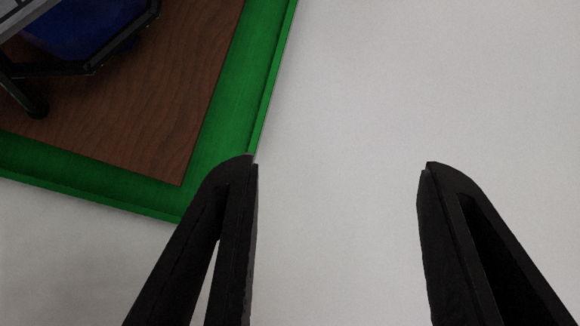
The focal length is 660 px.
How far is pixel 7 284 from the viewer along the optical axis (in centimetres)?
31.1

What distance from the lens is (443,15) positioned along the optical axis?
1.083 ft

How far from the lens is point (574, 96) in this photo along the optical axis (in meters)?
0.33

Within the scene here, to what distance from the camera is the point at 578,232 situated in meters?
0.32

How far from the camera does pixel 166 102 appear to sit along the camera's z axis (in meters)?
0.31

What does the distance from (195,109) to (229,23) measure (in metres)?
0.04

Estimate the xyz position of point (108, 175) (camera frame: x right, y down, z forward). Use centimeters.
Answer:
(-8.6, 0.6, 31.4)

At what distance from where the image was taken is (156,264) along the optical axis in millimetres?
94

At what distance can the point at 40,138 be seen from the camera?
0.31m

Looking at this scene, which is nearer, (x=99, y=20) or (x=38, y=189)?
(x=99, y=20)

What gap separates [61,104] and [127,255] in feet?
0.26

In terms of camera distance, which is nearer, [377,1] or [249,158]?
[249,158]

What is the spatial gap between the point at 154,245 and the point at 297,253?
0.224 ft

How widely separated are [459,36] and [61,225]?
21.5 centimetres

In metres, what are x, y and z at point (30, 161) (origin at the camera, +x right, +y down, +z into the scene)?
(-0.124, -0.001, 0.315)

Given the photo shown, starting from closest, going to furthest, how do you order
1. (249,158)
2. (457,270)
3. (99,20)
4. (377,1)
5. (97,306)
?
(457,270) < (249,158) < (99,20) < (97,306) < (377,1)

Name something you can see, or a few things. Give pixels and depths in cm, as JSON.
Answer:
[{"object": "tripod", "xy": [17, 88], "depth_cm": 27.4}]

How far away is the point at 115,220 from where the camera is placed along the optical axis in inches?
12.42
